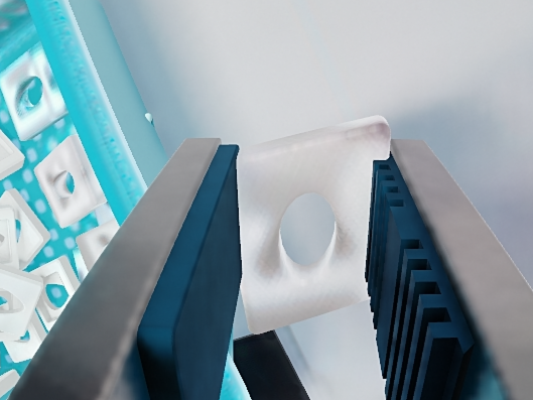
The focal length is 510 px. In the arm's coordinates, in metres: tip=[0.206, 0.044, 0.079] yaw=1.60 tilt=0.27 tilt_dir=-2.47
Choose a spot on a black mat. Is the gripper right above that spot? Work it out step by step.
Black mat: at (268, 383)
Going straight down, the gripper lands at: (350, 143)
Error right in the image ≈ -0.030 m
Error up in the image ≈ -0.100 m
Image right, in the arm's axes = (cos(yaw), sin(yaw)) = (cos(1.60), sin(1.60)) = (-0.029, 1.000)
Image up, in the arm's axes = (-sin(yaw), cos(yaw)) = (-1.000, -0.029)
Move = error right × image right + error up × image up = -0.030 × (-0.029, 1.000) + (-0.100) × (-1.000, -0.029) = (0.101, -0.027) m
New position = tip + move = (0.206, 0.044) + (0.101, -0.027) = (0.307, 0.017) m
Distance to move = √(0.101² + (-0.027)²) = 0.105 m
Lined up (within 0.02 m)? 0.105 ≥ 0.02, so no
